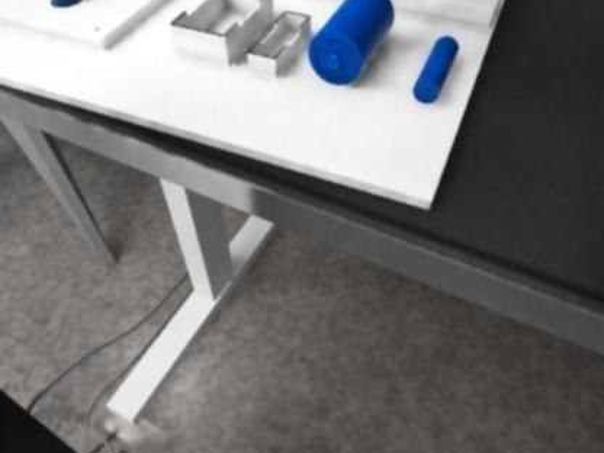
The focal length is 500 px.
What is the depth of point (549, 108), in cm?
28.6
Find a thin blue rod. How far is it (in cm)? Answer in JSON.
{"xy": [429, 77], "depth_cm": 27.2}
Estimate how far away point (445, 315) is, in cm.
106.9
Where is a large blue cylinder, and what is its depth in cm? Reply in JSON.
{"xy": [357, 31], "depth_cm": 27.4}
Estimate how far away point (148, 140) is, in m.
0.276
